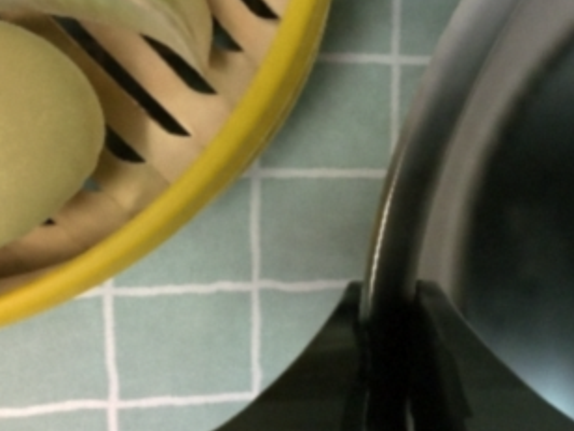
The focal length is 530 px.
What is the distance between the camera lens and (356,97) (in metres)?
0.18

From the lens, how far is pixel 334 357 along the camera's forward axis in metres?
0.08

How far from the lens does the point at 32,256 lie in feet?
0.53

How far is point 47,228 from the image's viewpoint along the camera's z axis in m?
0.16

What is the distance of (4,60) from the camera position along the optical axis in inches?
4.83

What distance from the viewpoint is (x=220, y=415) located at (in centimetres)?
19.7

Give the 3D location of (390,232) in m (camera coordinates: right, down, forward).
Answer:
(0.018, 0.003, 0.090)

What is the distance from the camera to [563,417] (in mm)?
65

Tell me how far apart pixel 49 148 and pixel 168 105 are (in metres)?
0.04

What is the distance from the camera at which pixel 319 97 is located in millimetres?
179

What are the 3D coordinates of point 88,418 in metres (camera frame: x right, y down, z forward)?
(-0.063, 0.067, 0.198)

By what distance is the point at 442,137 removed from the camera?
87 millimetres

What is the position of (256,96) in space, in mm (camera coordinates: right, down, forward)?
(-5, -26, 114)
